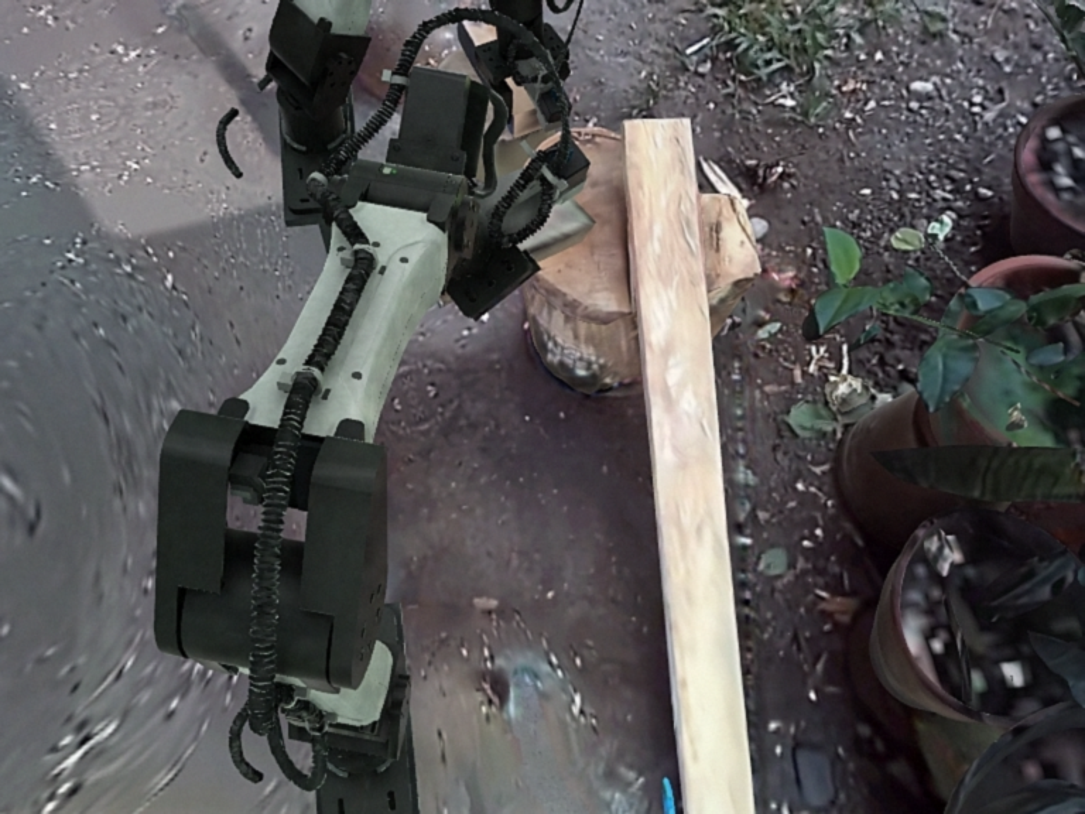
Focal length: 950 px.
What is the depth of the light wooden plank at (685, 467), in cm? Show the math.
Real size ~ 7.3 cm
Endpoints: (651, 470), (721, 464)
Size in the image = sqrt((721 - 651)**2 + (470 - 464)**2) = 70 px
Depth = focal length * real size / size in the image = 950 * 7.3 / 70 = 99.1 cm
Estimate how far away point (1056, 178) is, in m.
1.148
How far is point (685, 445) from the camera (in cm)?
96.4
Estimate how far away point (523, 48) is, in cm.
112.8
